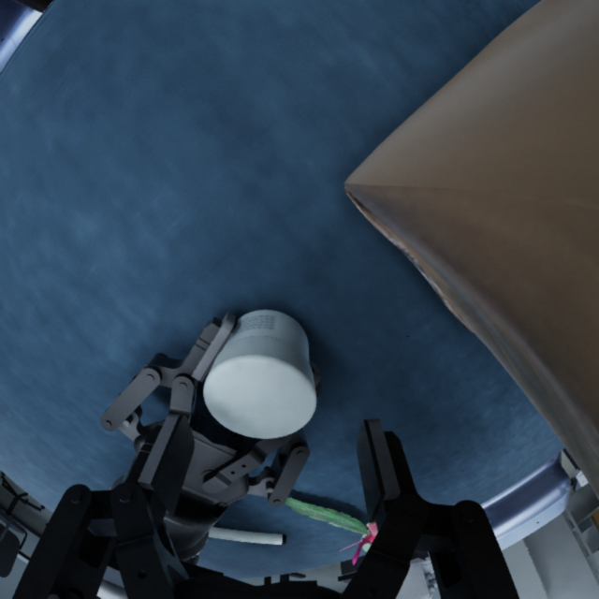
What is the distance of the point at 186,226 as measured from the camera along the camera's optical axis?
0.513 ft

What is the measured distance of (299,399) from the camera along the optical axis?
13.2 centimetres

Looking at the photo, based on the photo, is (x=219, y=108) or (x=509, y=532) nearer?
(x=219, y=108)

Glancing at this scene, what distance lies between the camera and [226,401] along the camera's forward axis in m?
0.13

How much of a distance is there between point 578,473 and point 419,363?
503 mm

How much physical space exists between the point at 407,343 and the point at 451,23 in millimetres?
207

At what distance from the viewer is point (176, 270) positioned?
166mm

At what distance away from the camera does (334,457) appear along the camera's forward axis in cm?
23.5

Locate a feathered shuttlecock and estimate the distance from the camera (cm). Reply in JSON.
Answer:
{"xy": [314, 513], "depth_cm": 25.1}

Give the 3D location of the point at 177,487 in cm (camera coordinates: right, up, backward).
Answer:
(-4.7, -7.2, -9.4)

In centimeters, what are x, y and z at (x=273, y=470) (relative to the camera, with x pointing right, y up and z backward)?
(-1.8, -12.0, -18.9)

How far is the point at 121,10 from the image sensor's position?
0.320ft

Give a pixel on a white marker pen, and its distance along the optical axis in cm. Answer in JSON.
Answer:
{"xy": [273, 538], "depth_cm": 29.5}

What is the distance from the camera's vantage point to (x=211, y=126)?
0.14 m

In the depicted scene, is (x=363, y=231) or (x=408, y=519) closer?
(x=408, y=519)

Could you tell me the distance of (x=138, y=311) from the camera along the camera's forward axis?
0.578 ft

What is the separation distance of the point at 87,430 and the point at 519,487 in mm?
665

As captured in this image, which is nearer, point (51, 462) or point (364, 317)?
point (364, 317)

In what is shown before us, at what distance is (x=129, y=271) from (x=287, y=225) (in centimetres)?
10.1
